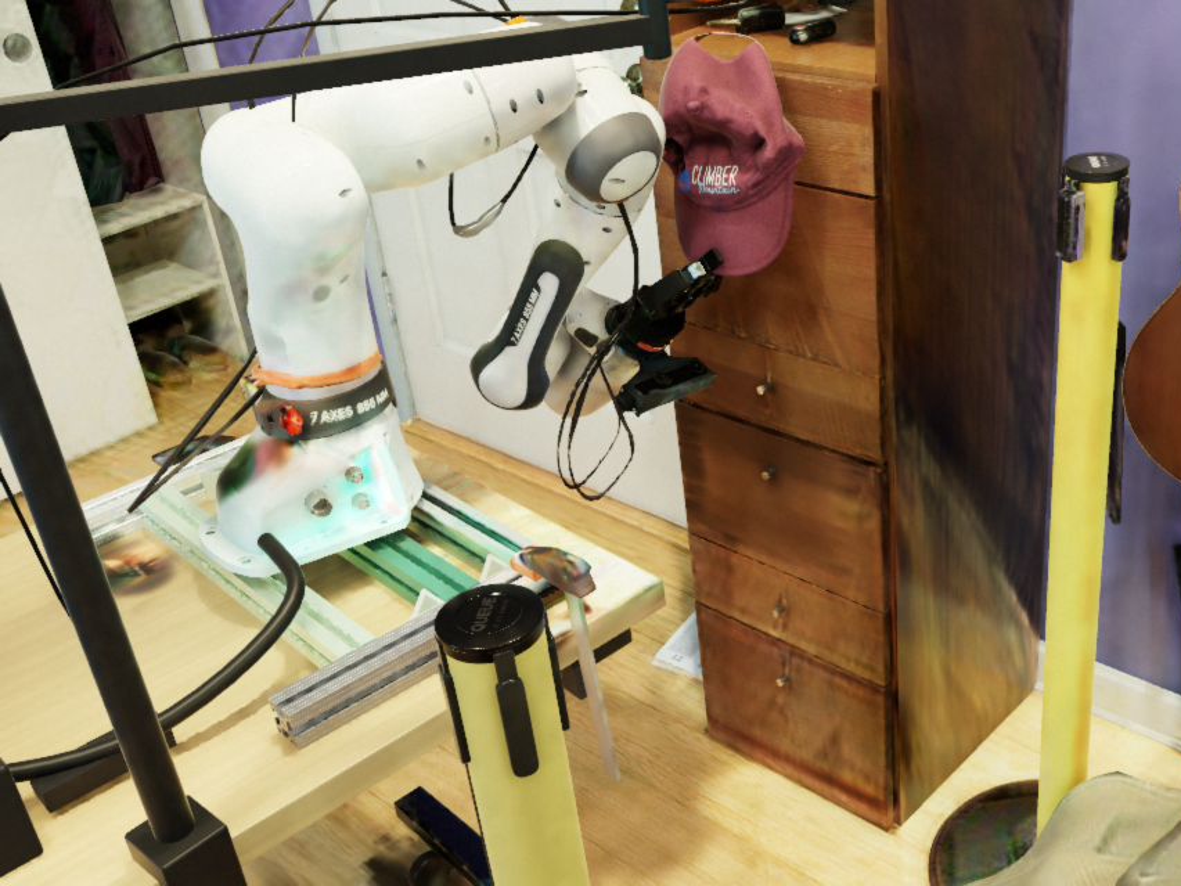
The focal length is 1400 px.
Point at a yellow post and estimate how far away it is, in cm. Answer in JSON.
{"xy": [1082, 431], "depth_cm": 156.1}
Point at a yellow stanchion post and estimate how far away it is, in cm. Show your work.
Location: (529, 755)
Edge pixels: (456, 749), (567, 729)
Size in pixels = √((567 − 456)² + (749 − 729)²) = 113 px
Real size ≈ 7.1 cm
Distance from the camera = focal length × real size ÷ size in pixels = 1400 × 7.1 ÷ 113 = 88.0 cm
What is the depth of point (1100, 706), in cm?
221.4
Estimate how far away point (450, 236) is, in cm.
290.4
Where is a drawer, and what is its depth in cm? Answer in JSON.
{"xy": [823, 710], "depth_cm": 202.1}
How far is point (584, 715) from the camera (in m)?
2.324
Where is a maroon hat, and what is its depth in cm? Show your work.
Location: (733, 108)
Edge pixels: (667, 166), (802, 138)
Size in pixels = √((802 − 667)² + (166 − 138)²) = 138 px
Real size ≈ 16.3 cm
Distance from the camera = focal length × real size ÷ size in pixels = 1400 × 16.3 ÷ 138 = 165.4 cm
